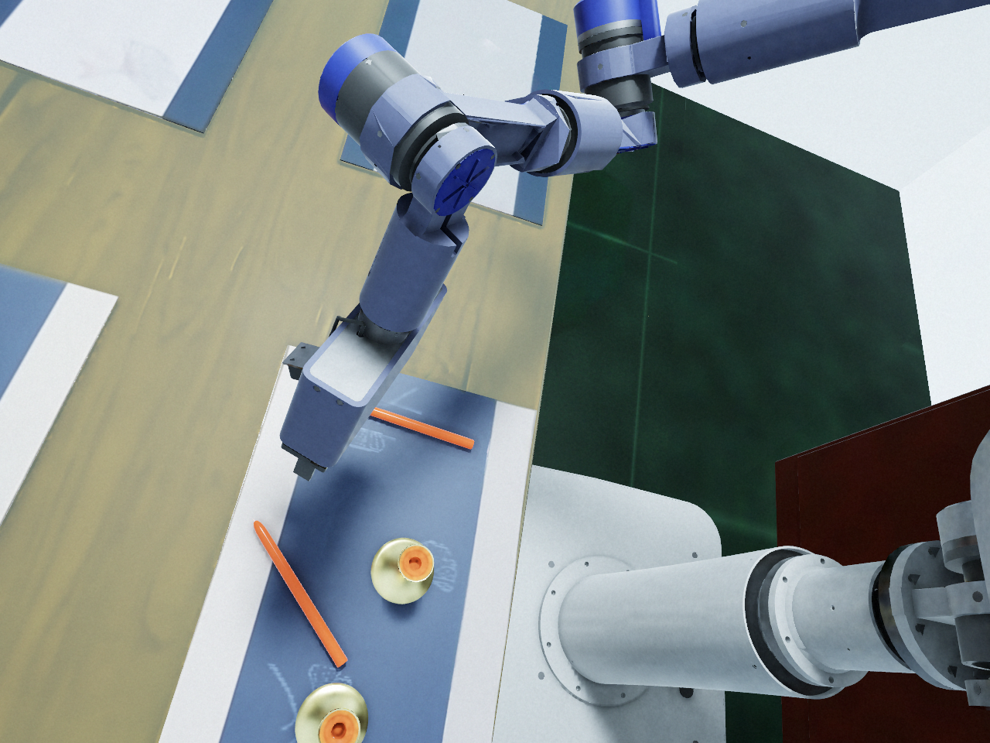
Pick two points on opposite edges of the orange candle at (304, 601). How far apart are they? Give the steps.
True size ≈ 16.6 cm
Edges: (253, 518), (342, 663)
Apparent size = sqrt((342 - 253)^2 + (663 - 518)^2) = 170 px
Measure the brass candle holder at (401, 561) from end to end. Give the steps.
True size ≈ 6.5 cm
Edges: (402, 538), (402, 603)
Apparent size = 603 - 538 = 65 px
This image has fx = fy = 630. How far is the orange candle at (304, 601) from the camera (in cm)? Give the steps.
Depth = focal length * true size / apparent size = 630 * 16.6 / 170 = 61.5 cm
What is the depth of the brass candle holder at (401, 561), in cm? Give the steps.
Depth = focal length * true size / apparent size = 630 * 6.5 / 65 = 63.0 cm
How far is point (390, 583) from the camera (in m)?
0.642
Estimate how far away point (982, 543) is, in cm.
43.2
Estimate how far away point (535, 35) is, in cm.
105.6
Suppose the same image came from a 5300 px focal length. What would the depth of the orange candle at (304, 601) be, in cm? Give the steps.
Depth = focal length * true size / apparent size = 5300 * 16.6 / 170 = 517.5 cm
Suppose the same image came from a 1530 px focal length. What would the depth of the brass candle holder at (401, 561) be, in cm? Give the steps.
Depth = focal length * true size / apparent size = 1530 * 6.5 / 65 = 153.0 cm
